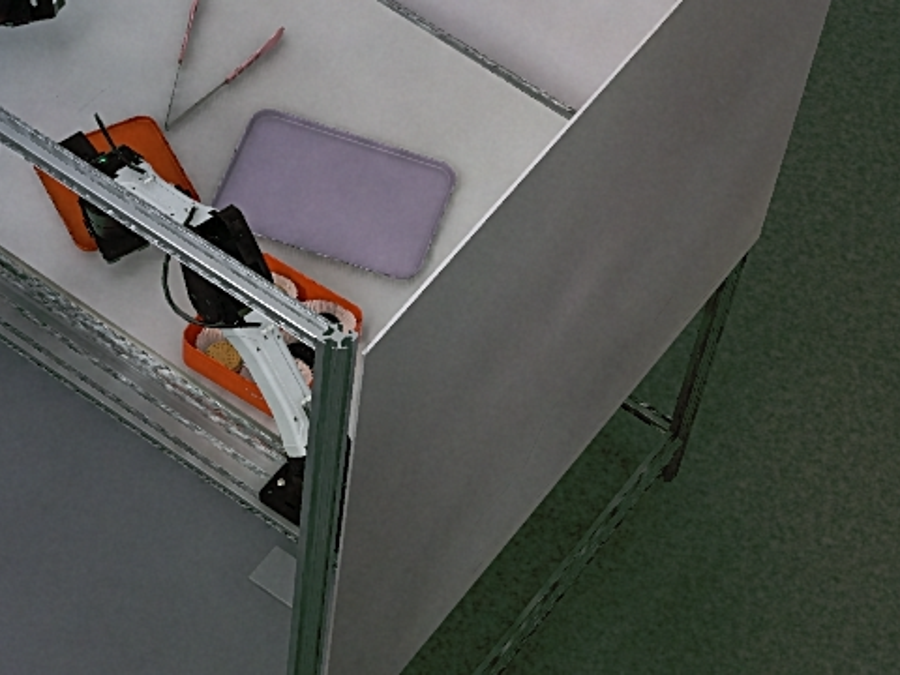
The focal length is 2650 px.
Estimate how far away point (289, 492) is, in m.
3.499
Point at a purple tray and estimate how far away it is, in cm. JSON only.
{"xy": [332, 212], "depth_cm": 378.4}
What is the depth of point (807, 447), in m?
4.546
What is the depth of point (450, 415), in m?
2.963
